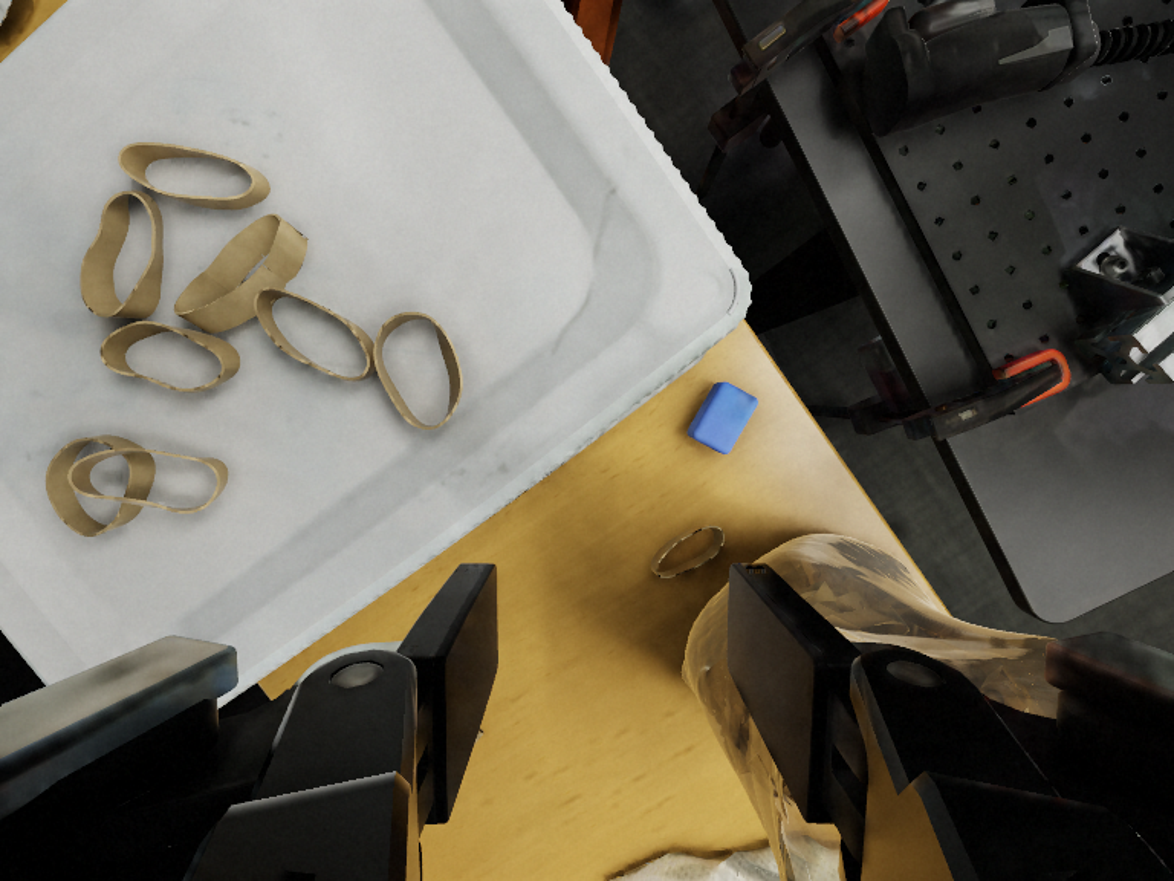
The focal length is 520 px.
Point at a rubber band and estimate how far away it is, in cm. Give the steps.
Location: (690, 566)
Edges: (651, 569), (722, 533)
Span in pixels = sqrt((722 - 651)^2 + (569 - 533)^2) = 80 px
Actual span: about 5.7 cm
Distance from the camera = focal length * actual span / span in pixels = 520 * 5.7 / 80 = 37.0 cm
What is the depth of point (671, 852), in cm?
39.7
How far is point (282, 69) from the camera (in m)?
0.215
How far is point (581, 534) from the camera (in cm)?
38.3
